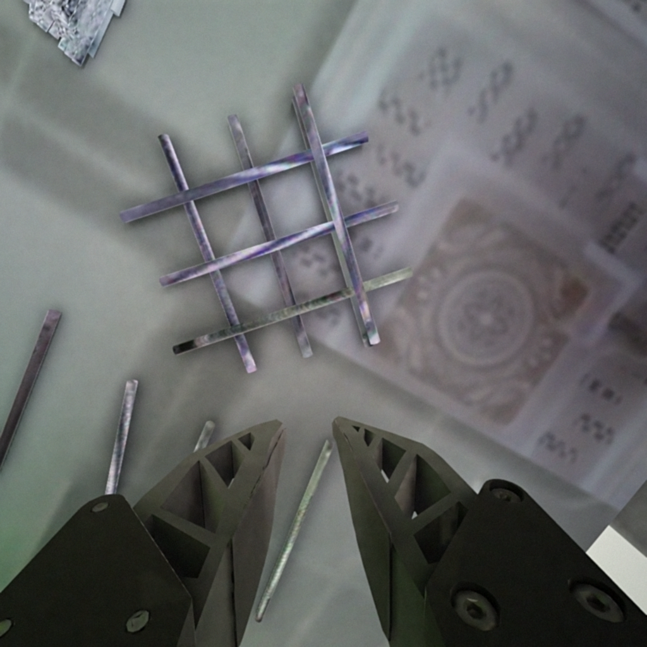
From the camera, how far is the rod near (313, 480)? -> about 0.17 meters
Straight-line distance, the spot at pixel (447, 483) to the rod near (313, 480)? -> about 0.11 meters
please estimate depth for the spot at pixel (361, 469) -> about 0.08 meters
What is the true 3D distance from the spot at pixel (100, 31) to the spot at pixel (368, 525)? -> about 0.20 meters
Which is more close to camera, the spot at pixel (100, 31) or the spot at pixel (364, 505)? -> the spot at pixel (364, 505)
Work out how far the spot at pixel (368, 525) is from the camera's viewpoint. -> about 0.07 meters
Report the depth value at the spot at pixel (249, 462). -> about 0.08 meters
